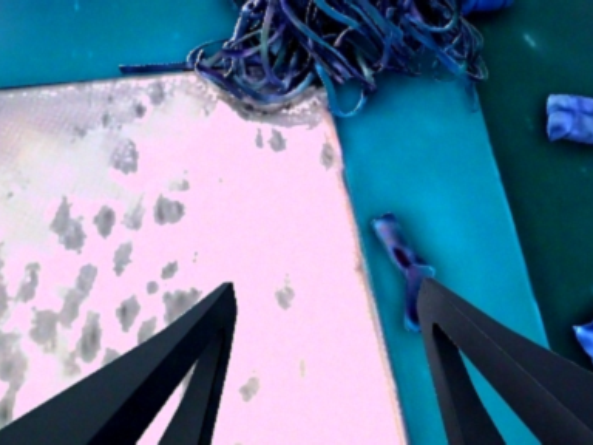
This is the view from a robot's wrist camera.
(1) In the wrist cam, what up/down offset separates the end effector's pointing axis from the surface at (82, 68)? [centimetres]
Solution: 5.9 centimetres up
(2) How far do I need to slide sideways to line up with the surface at (201, 269)? [centimetres]
Solution: 6.7 centimetres to the left
(3) Tell me how much farther the gripper must advance to line up with the surface at (82, 68). [centimetres]
Solution: 13.6 centimetres
